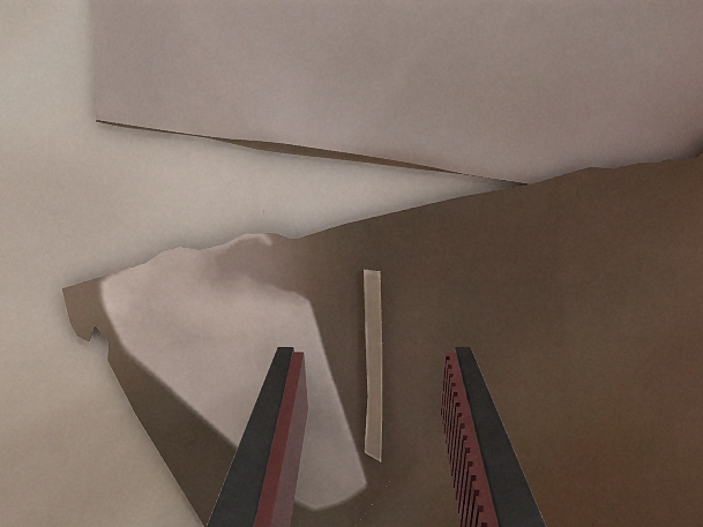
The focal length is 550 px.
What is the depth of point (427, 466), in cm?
21.7
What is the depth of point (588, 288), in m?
0.20
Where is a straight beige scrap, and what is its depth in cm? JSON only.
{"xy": [376, 443], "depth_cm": 21.2}
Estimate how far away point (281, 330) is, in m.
0.20
